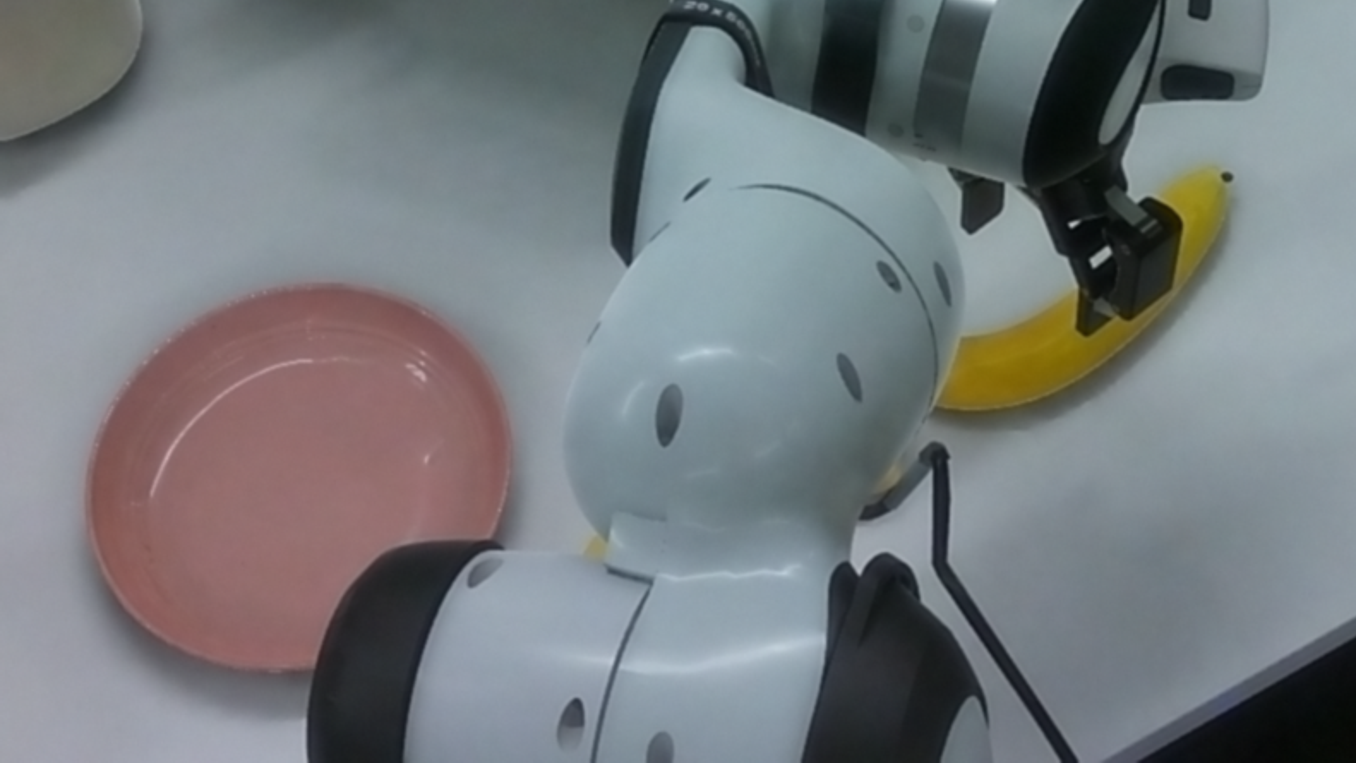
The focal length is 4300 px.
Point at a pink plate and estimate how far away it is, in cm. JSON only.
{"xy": [340, 441], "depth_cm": 201.4}
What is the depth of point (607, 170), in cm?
209.4
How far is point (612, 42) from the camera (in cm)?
213.6
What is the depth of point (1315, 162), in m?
2.06
